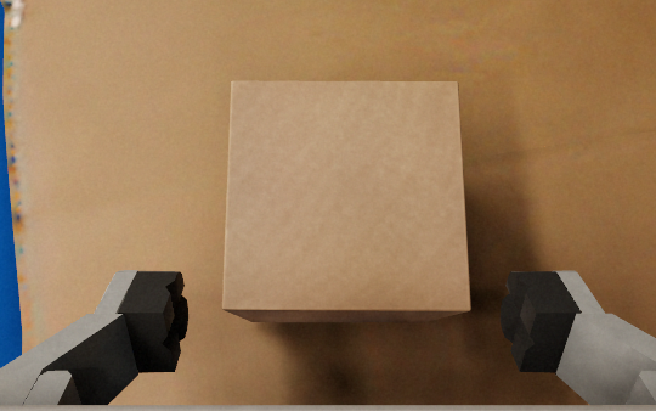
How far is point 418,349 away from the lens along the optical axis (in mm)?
183

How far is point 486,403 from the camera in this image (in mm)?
179

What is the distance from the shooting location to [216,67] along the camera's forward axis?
0.687 ft

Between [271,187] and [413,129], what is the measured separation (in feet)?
0.128

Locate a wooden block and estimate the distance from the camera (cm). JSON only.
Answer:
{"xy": [310, 174], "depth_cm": 13.5}

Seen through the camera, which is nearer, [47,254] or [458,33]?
[47,254]

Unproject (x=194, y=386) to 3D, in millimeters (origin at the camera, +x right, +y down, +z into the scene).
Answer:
(-45, 61, 178)

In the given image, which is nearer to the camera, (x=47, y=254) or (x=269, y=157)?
(x=269, y=157)

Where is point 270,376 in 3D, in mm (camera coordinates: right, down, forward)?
(-20, 58, 180)

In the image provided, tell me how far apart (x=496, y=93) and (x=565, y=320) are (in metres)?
0.117

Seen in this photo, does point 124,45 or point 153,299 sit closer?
point 153,299

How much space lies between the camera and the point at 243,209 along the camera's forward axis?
133mm

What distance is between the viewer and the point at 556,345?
0.386ft

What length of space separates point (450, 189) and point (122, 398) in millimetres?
127

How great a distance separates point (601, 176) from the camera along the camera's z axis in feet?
0.657

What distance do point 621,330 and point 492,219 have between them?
9.0cm

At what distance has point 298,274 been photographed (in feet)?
0.423

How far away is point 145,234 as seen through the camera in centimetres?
19.2
